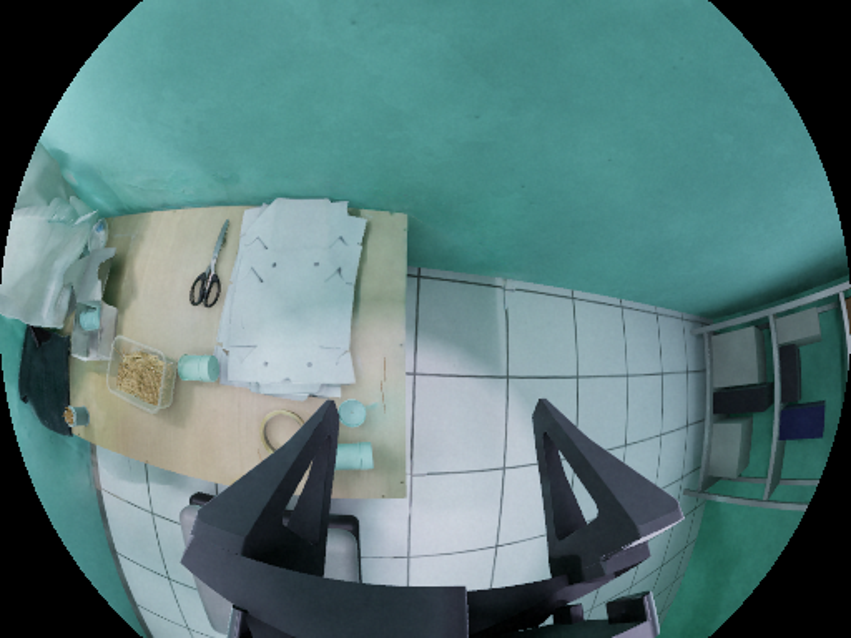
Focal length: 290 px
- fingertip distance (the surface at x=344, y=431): 41.8 cm.
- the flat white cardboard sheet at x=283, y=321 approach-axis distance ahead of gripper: 31.0 cm.
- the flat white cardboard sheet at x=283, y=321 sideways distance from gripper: Left by 25.6 cm.
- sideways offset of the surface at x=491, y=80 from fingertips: Right by 7.6 cm.
